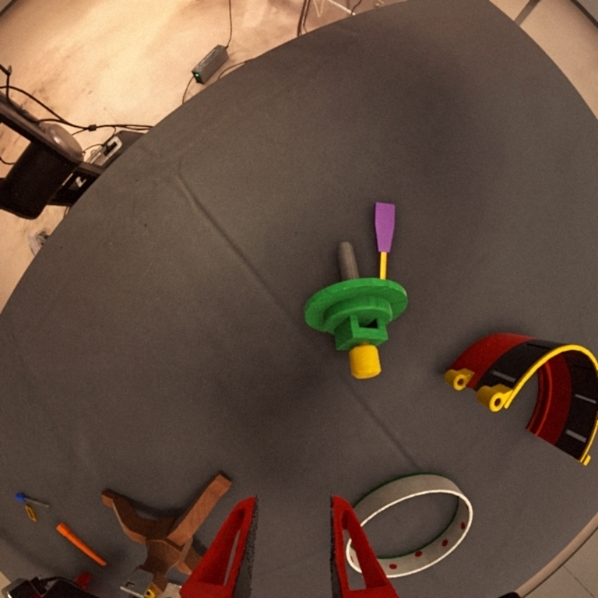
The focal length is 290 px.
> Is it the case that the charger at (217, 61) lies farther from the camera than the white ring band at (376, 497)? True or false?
true
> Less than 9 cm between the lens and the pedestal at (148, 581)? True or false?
false
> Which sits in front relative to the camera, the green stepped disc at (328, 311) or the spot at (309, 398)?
the green stepped disc at (328, 311)
